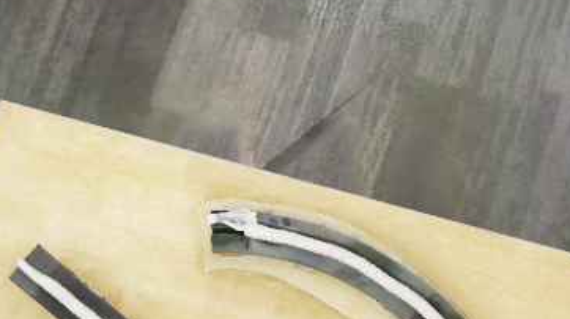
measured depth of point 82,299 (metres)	2.43
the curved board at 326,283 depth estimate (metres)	2.40
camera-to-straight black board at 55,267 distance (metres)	2.44
